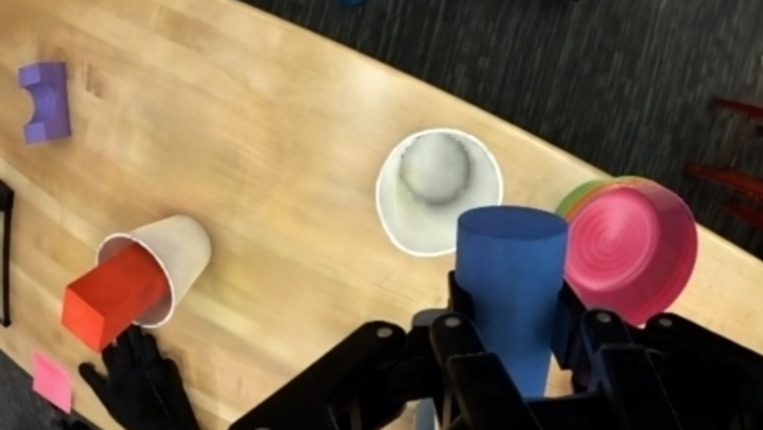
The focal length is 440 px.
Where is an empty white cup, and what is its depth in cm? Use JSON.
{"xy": [454, 180], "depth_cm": 34.9}
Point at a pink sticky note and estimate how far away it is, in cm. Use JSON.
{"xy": [54, 383], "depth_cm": 40.6}
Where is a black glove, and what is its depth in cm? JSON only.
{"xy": [140, 367], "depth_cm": 38.0}
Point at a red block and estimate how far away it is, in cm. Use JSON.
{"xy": [95, 294], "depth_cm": 22.1}
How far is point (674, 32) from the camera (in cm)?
128.6
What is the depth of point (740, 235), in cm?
141.4
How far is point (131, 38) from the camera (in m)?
0.331
